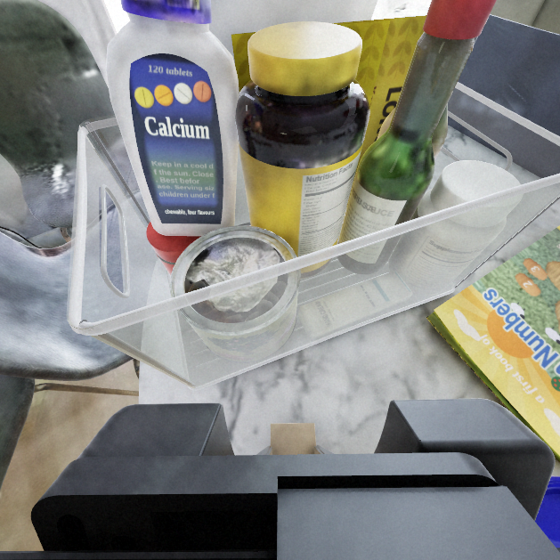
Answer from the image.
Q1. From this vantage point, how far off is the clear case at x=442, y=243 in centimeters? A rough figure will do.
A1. Approximately 14 cm

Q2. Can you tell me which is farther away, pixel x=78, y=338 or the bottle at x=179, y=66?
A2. Pixel x=78, y=338

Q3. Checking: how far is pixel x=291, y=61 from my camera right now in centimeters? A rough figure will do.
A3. Approximately 11 cm

